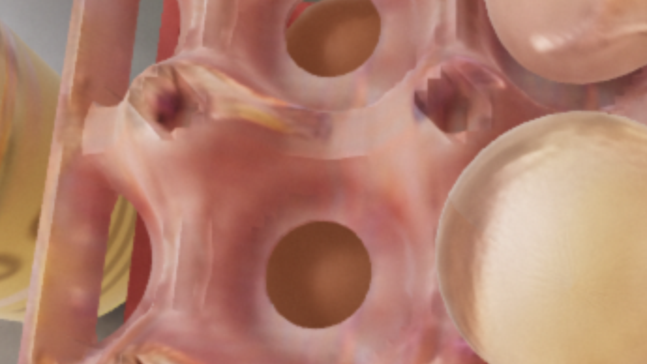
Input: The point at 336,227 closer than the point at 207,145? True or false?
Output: False
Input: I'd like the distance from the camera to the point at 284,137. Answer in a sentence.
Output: Relative to the camera, the point at 284,137 sits at a depth of 165 millimetres.
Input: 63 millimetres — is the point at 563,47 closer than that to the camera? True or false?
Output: False
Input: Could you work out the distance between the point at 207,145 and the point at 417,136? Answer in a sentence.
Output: The direct distance between the point at 207,145 and the point at 417,136 works out to 35 millimetres.
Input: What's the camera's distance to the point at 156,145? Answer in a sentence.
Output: The range from the camera to the point at 156,145 is 155 millimetres.
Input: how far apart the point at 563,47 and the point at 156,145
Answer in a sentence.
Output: Taking depth into account, the point at 563,47 and the point at 156,145 are 69 millimetres apart.
